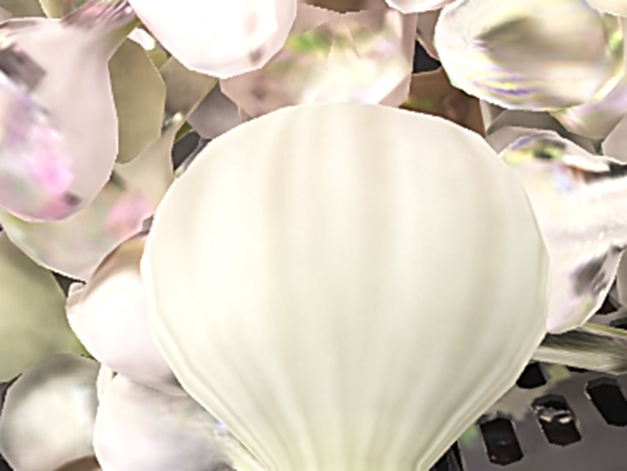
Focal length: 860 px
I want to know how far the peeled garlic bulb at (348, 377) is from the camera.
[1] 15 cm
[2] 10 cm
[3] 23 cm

2

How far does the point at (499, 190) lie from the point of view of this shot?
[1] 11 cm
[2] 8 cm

1

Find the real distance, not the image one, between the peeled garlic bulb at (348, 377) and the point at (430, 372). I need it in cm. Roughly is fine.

1 cm

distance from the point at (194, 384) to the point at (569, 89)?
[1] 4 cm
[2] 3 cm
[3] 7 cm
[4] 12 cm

4

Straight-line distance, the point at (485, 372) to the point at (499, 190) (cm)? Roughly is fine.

2 cm

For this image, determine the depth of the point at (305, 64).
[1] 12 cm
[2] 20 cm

2

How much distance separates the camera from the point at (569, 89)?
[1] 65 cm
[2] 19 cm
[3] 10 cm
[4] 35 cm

2

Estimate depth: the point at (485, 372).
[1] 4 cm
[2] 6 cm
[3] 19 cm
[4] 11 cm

4

